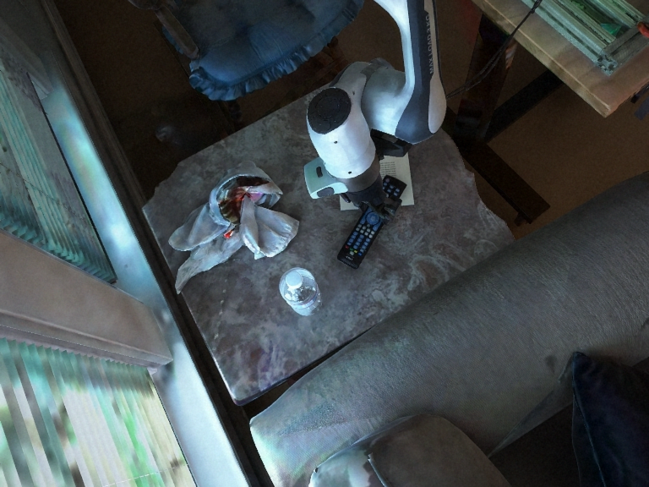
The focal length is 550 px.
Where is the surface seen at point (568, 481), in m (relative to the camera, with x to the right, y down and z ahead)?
(0.473, 0.462, 1.069)

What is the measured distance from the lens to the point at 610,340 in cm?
92.5

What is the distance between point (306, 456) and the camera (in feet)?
2.903

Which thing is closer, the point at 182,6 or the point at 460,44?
the point at 182,6

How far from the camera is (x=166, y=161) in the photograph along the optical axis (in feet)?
6.092

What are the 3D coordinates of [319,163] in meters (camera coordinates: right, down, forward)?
(-0.008, -0.137, 0.944)

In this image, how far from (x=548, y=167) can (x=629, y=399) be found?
1006mm

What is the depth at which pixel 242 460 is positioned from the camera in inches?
53.17

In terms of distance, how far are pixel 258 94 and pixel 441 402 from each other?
1.348m

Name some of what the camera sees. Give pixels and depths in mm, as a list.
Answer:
- black remote [354,246]: 1083 mm
- clear water bottle [309,294]: 950 mm

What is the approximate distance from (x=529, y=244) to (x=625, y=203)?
189 millimetres

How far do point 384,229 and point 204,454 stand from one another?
57.3 cm

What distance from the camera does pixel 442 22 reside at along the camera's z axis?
193.0 cm

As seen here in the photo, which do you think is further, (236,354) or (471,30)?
(471,30)

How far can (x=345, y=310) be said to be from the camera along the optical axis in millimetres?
1093

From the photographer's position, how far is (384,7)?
0.734 metres

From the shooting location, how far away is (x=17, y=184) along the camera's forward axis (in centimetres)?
85.6
